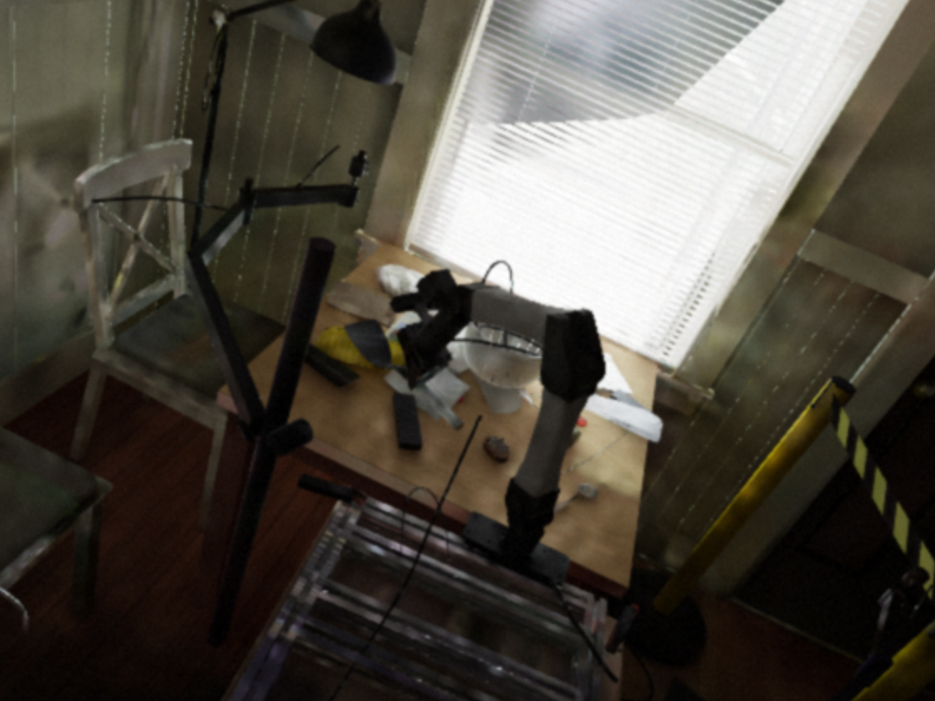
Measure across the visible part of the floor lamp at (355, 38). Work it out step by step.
True span: about 19.1 cm
Opposite edges: (312, 50), (386, 31)
Span in pixels = sqrt((386 - 312)^2 + (50 - 31)^2) = 76 px
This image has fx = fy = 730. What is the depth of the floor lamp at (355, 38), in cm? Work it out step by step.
Distance = focal length * true span / span in pixels = 730 * 19.1 / 76 = 183.5 cm
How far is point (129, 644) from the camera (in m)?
1.761
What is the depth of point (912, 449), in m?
2.128
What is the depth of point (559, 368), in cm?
113.0
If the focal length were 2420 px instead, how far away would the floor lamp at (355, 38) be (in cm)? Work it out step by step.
Distance = focal length * true span / span in pixels = 2420 * 19.1 / 76 = 608.2 cm
